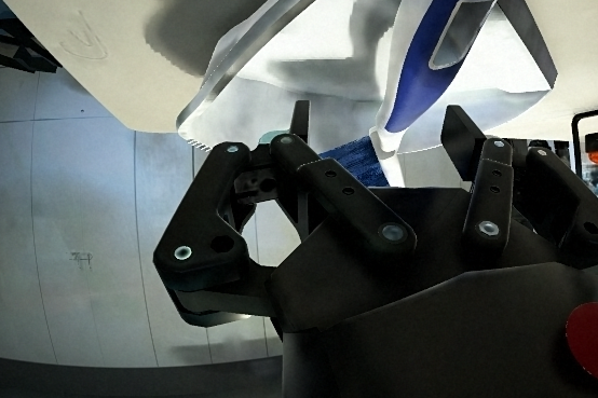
- Quick check: fingertips to the surface at (325, 94), along the approach axis, how far? Answer in m. Use a full sentence.
- Moving straight along its axis, the tool tip reaches the level of the surface at (325, 94) after 0.108 m.
- What is the projected distance from the fingertips to the surface at (570, 72) along the approach direction? Answer in m. Use a full sentence.
- To be level with the surface at (570, 72), the gripper must still advance 0.064 m.
- Where is the surface at (325, 94) left-right relative to the gripper fingers, and how far? Answer in m. Use a full sentence.
- Compared with the fingertips, the surface at (325, 94) sits off to the side by 0.025 m left.
- In the direction the gripper is pointing, how far off is the surface at (144, 78)? Answer in m. Use a full sentence.
- The axial distance from the jaws to the surface at (144, 78) is 0.054 m.
- Give the horizontal offset in the image from the fingertips to the surface at (144, 78). Answer in m. Use a full sentence.
- The left/right gap between the gripper fingers and the surface at (144, 78) measures 0.152 m left.
